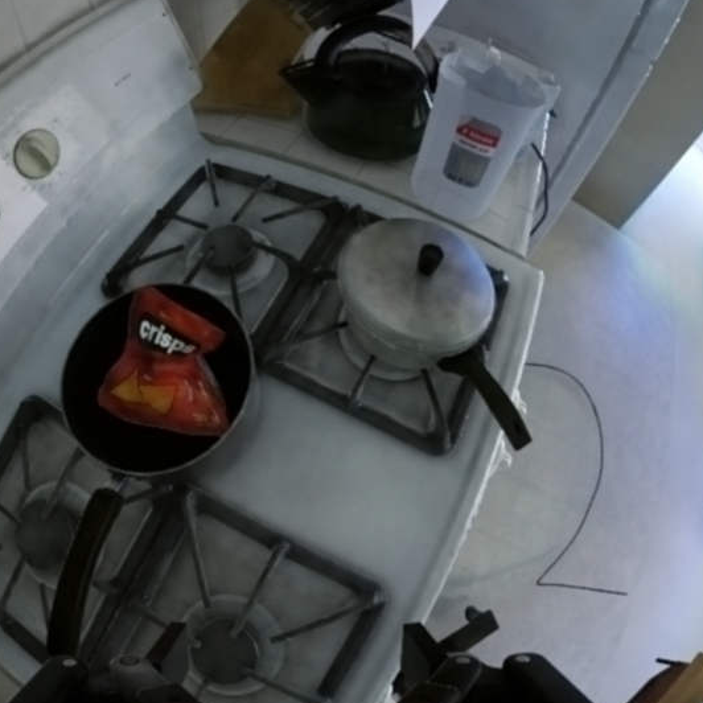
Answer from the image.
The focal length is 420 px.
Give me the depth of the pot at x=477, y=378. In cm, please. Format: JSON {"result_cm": 36.1}
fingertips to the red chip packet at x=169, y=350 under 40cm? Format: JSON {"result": true}
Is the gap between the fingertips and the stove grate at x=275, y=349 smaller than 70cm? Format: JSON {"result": true}
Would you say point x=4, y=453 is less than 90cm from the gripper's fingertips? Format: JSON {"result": true}
